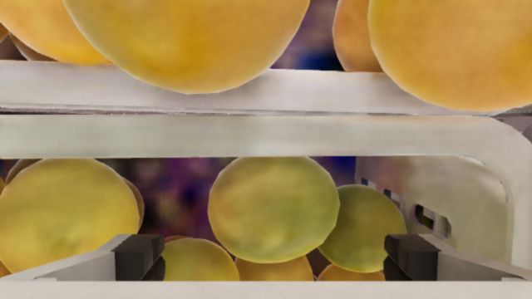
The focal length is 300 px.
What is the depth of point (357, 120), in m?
0.105
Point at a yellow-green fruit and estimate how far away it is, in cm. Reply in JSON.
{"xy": [247, 213], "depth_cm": 12.7}
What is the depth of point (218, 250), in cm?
16.5
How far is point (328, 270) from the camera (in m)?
0.206
